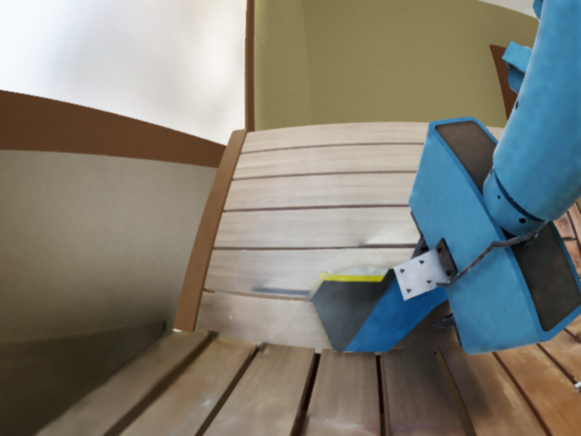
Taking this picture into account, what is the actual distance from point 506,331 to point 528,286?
29 millimetres

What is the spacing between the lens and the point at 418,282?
160 mm

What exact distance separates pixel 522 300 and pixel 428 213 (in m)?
0.10

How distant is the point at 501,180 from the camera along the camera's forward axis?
0.08 meters

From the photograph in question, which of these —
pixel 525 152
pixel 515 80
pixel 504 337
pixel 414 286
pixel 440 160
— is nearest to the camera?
pixel 525 152

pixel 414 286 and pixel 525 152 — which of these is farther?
pixel 414 286

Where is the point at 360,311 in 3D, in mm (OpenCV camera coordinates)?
(72, 95, 237)

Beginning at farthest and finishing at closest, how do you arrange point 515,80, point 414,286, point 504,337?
point 515,80 → point 414,286 → point 504,337

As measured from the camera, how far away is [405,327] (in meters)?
0.22

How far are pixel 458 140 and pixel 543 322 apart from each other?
0.367ft

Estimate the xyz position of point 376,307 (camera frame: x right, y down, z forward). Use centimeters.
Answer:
(8.8, 9.2, 23.5)

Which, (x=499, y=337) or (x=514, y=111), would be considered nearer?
(x=514, y=111)

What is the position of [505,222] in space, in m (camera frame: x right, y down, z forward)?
(0.101, 0.002, 0.088)

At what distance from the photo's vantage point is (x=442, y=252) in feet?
0.49

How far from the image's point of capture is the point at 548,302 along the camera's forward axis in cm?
6.6

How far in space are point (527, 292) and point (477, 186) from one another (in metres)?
0.06

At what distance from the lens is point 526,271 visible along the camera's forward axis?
0.08m

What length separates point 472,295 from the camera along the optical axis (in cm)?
11.8

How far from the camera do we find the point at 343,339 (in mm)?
225

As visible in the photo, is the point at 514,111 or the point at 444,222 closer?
the point at 514,111

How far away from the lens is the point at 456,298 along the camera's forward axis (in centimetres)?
14.0

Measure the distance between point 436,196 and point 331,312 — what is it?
0.16m

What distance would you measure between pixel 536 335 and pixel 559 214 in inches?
2.08
